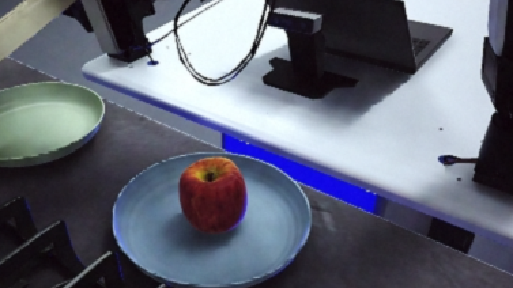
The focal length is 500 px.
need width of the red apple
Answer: about 6.4 centimetres
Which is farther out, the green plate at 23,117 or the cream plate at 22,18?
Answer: the green plate
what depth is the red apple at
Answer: about 46.6 centimetres
